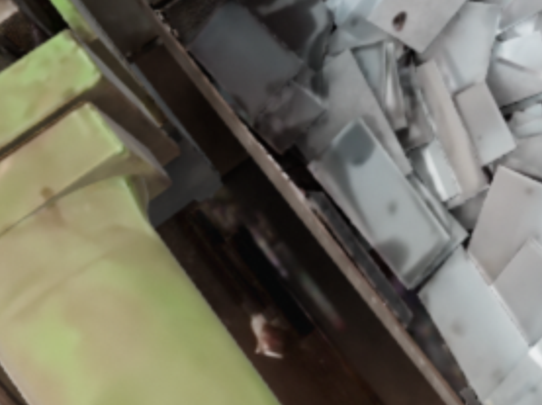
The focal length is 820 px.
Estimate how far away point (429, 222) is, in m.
0.58
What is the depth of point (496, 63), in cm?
64.8
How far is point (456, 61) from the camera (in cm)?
63.8
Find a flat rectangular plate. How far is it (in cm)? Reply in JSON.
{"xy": [462, 327], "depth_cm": 58.2}
